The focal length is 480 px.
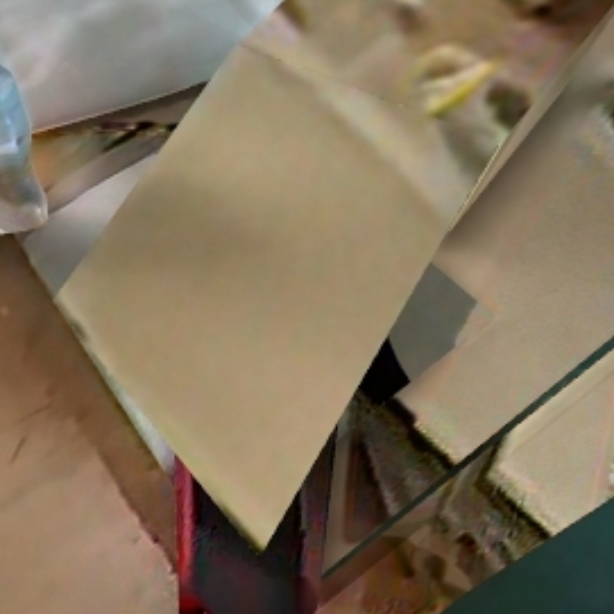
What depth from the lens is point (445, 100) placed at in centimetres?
34.9

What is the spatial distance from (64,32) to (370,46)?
0.23 m

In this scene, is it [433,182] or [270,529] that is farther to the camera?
[433,182]

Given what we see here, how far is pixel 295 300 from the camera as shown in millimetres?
280

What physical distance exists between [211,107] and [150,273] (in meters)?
0.11

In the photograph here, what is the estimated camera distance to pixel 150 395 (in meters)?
0.25

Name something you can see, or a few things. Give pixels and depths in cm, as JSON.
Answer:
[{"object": "cardboard box", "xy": [381, 64], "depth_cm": 35.8}]

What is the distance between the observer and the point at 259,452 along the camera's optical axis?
23.8 cm

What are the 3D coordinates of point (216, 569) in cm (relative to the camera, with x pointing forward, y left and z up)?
(25.9, 5.6, -16.1)

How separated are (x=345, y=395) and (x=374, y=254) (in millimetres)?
85

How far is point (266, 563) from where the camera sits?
0.27m

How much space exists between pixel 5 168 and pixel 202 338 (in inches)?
5.10

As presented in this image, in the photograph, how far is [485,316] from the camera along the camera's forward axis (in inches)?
15.18

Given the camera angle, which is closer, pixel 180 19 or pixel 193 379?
pixel 193 379

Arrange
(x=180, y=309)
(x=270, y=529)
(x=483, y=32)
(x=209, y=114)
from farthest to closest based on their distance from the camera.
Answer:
(x=483, y=32), (x=209, y=114), (x=180, y=309), (x=270, y=529)

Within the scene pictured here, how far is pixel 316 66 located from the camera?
1.154 ft

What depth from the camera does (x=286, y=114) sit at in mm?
335

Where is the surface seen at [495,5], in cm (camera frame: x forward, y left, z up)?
(39.3, -11.3, 17.7)
